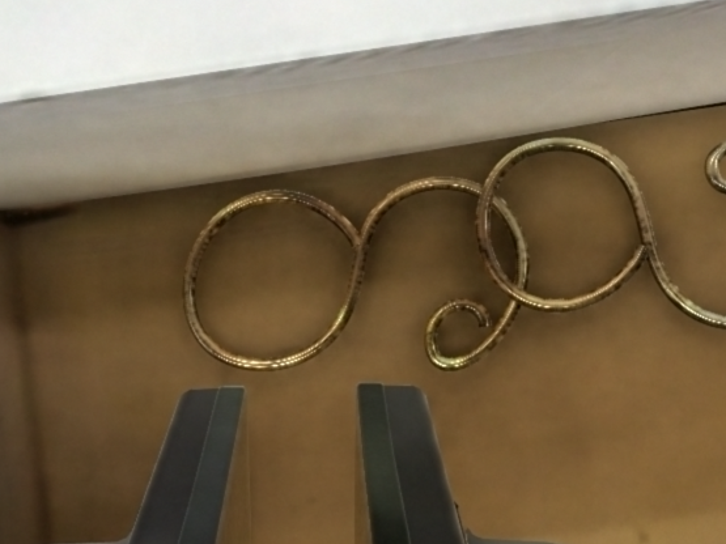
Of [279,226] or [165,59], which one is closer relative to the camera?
[165,59]

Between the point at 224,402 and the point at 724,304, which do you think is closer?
the point at 224,402

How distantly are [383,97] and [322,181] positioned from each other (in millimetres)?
68

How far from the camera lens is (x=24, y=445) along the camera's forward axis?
16.2 cm

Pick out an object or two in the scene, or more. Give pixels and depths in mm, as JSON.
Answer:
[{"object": "metal hook", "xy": [370, 226], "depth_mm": 175}]

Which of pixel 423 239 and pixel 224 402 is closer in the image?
pixel 224 402

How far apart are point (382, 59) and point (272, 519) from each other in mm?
114

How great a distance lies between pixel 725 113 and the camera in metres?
0.179

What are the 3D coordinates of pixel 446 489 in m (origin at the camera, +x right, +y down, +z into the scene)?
(0.007, 0.018, 0.073)

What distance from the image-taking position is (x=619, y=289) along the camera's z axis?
0.176 meters

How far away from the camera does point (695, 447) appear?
0.171m

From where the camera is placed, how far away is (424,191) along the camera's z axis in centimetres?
17.7

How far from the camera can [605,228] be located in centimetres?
17.8

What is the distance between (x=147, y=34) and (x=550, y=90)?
0.236ft

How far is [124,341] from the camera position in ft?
0.559

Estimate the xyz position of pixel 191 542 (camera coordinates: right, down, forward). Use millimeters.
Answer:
(-13, 20, 64)

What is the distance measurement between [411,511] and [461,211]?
11.7 centimetres

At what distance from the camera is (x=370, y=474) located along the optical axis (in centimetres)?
7.4
